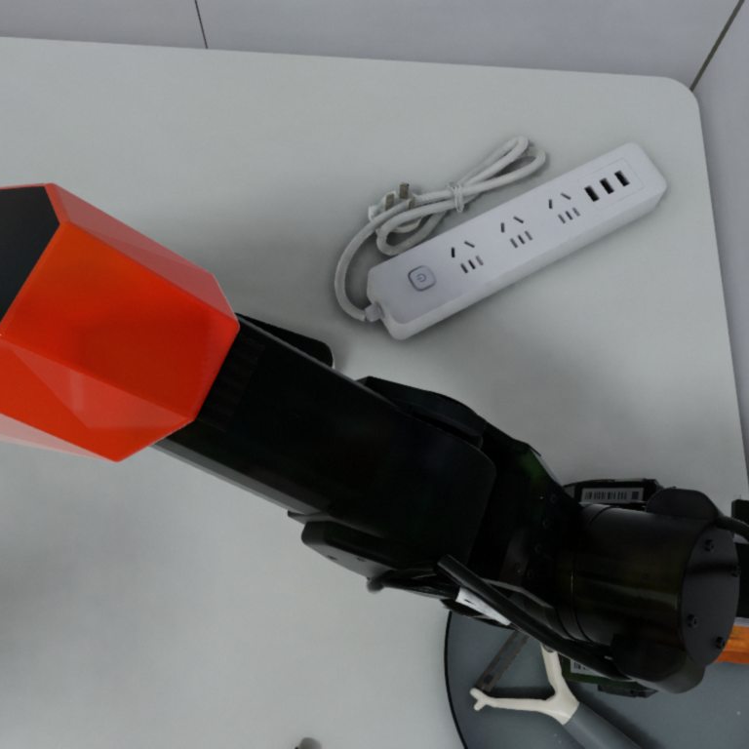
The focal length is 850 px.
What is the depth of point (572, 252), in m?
0.64
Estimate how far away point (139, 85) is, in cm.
65.0
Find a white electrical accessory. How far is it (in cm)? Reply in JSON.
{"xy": [385, 219], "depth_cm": 61.0}
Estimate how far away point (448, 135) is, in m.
0.67
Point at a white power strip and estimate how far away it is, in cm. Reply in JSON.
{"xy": [611, 194], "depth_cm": 62.7}
